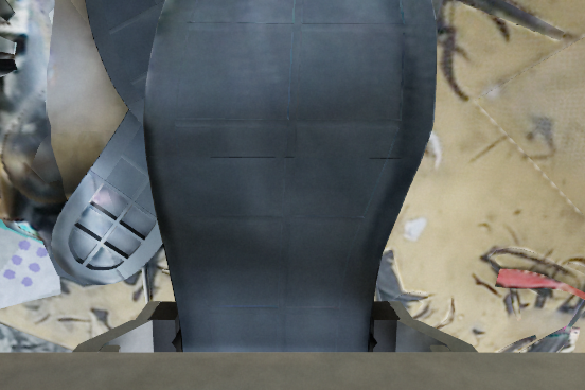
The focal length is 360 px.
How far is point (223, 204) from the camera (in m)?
0.127
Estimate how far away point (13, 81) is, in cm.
23.8
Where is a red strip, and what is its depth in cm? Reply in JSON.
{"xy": [515, 281], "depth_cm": 27.8}
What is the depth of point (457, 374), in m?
0.086
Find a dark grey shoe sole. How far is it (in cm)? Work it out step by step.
Location: (325, 23)
Endpoints: (144, 111), (434, 111)
Apparent size = 434 − 144 = 290 px
True size ≈ 10.1 cm
Depth = focal length × true size ÷ apparent size = 360 × 10.1 ÷ 290 = 12.5 cm
